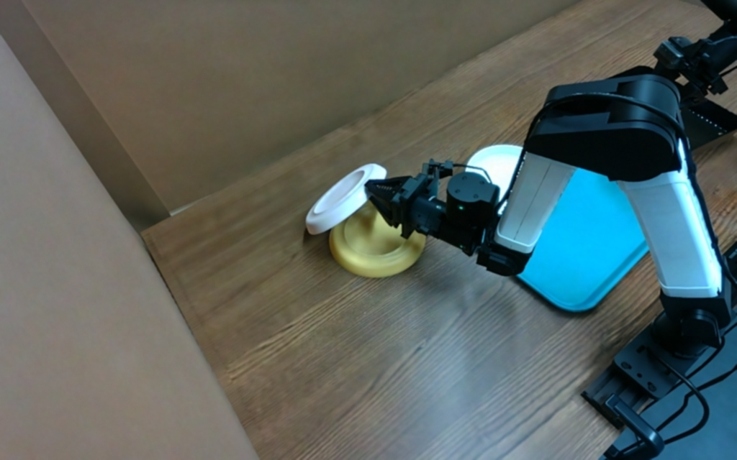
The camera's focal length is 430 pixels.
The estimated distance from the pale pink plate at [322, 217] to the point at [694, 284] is 521 millimetres.
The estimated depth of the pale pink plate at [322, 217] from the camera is 735 millimetres.
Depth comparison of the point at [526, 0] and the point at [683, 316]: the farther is the point at [526, 0].
